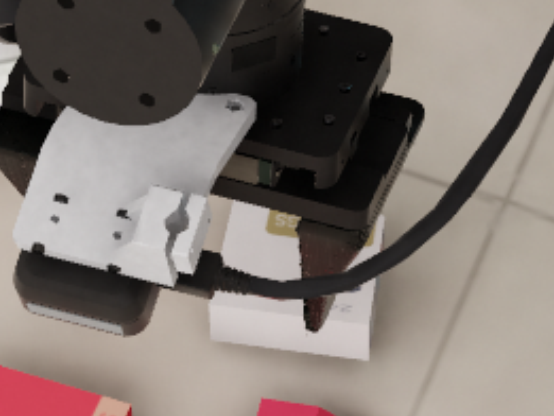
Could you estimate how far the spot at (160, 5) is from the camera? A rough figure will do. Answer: It's about 4 feet away.
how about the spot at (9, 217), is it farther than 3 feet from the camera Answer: yes
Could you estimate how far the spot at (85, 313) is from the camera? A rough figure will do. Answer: Roughly 5 feet.
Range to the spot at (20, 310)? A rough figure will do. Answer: Somewhere near 5 feet.
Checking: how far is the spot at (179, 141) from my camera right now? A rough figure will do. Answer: Close to 5 feet.
